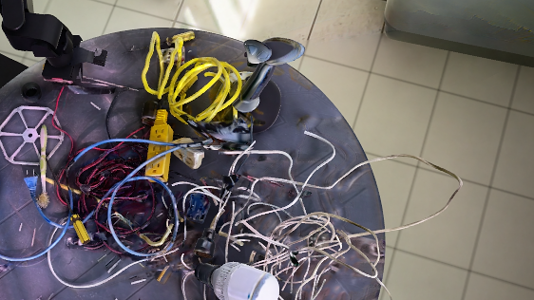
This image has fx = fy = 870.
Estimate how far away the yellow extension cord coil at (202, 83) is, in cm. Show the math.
Actual span ≈ 14.8 cm
Endpoints: (182, 122), (216, 60)
Apparent span = √((216 − 182)² + (122 − 60)²) = 71 px
Depth = focal length × actual span ÷ apparent span = 870 × 14.8 ÷ 71 = 181.4 cm
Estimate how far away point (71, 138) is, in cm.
189.0
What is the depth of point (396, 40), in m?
2.724
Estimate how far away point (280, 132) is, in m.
1.857
